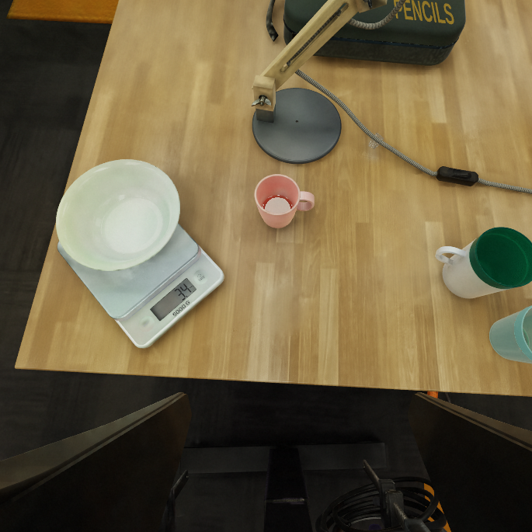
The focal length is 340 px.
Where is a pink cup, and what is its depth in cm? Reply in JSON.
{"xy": [271, 196], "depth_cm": 51.8}
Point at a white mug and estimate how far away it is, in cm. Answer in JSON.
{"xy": [494, 270], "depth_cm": 48.0}
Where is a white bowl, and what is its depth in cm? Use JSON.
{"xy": [126, 233], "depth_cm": 48.0}
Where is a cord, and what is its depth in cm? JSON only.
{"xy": [376, 139], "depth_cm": 54.2}
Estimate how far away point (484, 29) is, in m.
0.654
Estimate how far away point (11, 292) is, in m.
1.206
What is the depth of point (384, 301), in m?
0.487
